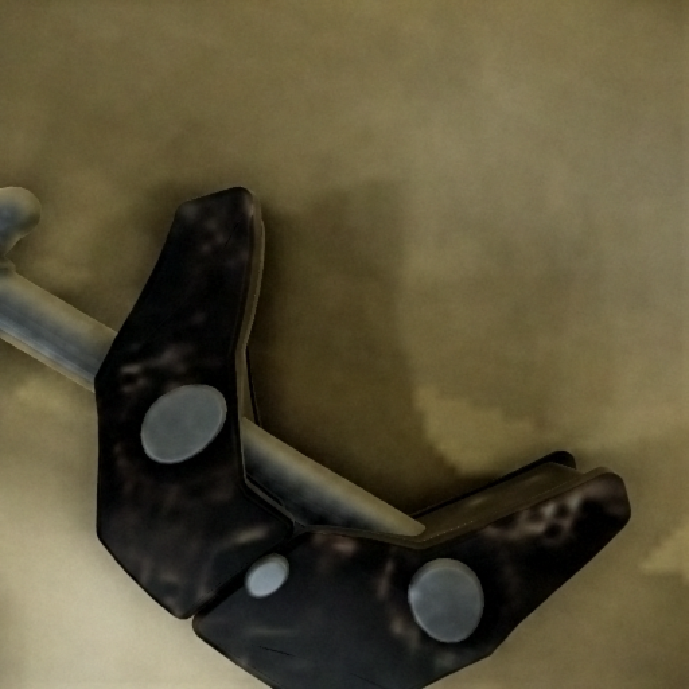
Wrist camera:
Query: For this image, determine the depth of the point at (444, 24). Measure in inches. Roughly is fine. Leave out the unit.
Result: 5
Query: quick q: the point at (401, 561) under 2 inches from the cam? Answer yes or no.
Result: No
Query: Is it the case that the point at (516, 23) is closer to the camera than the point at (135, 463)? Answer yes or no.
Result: No
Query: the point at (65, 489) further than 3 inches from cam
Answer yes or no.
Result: Yes
